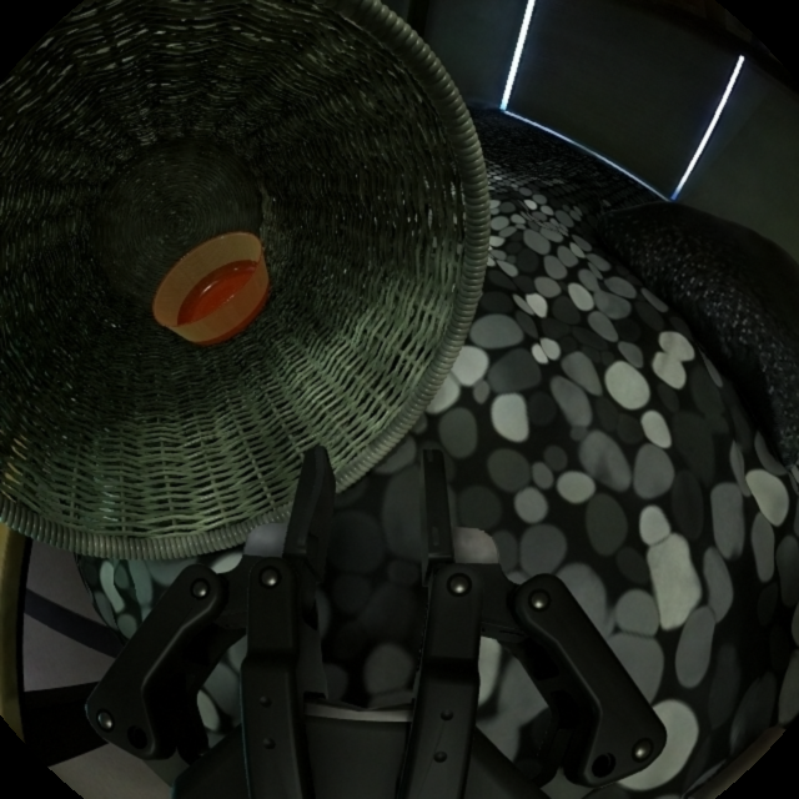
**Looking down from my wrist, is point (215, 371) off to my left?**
Yes

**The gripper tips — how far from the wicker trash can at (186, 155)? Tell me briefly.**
Measured from the fingertips, the wicker trash can at (186, 155) is 33.4 centimeters away.

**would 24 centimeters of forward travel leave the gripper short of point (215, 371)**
No

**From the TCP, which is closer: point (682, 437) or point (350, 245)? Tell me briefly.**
Of point (682, 437) and point (350, 245), the fingers are closer to point (350, 245).

